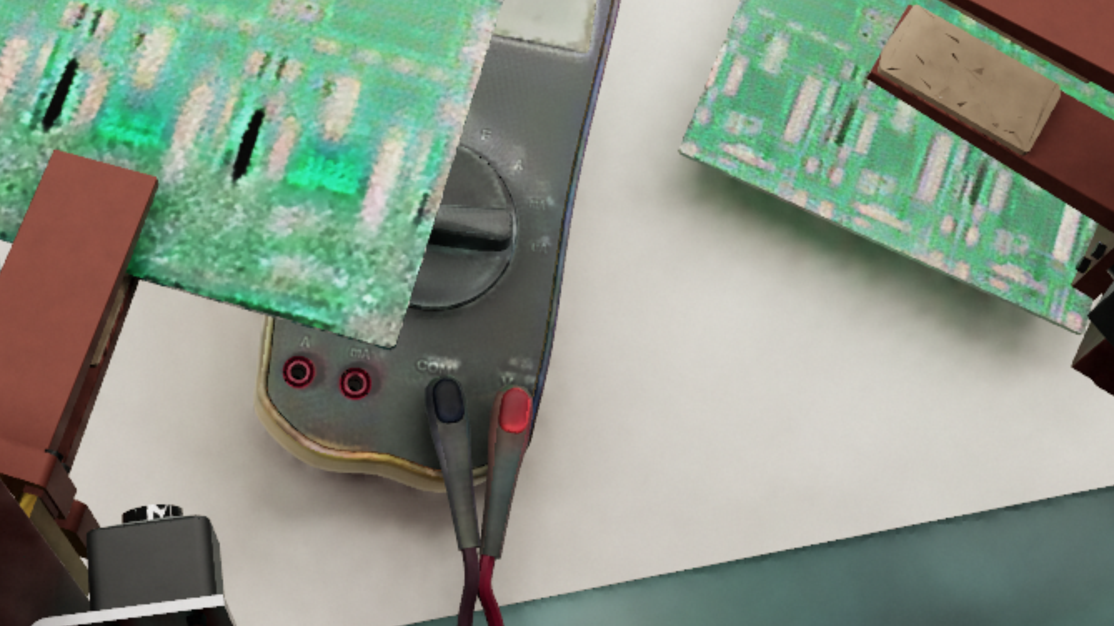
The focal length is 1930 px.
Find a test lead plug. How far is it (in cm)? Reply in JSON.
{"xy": [440, 413], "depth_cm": 51.3}
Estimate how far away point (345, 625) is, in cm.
53.2
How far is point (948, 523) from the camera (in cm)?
57.2
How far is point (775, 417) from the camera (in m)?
0.581
